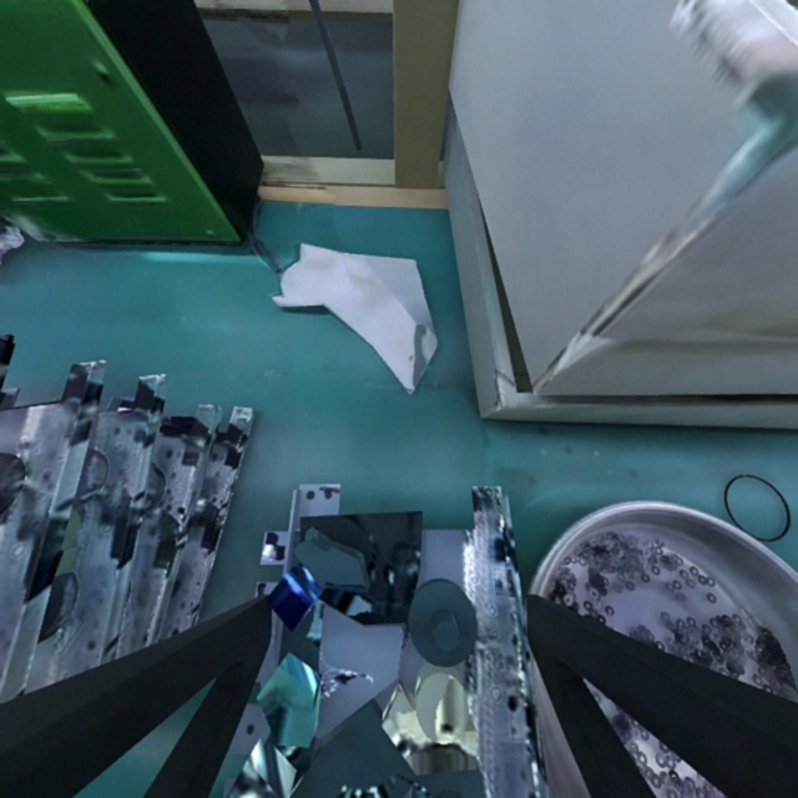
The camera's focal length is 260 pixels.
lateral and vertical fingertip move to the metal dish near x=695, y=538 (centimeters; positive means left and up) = [-13.9, 0.3]
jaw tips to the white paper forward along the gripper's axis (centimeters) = 9.0
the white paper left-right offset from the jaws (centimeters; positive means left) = 1.6
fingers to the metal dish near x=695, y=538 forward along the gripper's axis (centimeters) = 4.2
